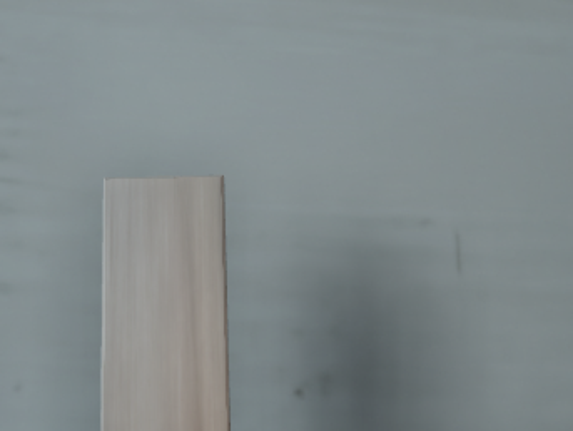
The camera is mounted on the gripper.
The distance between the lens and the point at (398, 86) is 19 cm.
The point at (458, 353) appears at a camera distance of 18 cm.
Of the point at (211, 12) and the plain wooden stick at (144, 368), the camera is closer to the plain wooden stick at (144, 368).
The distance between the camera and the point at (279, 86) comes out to 19 cm.
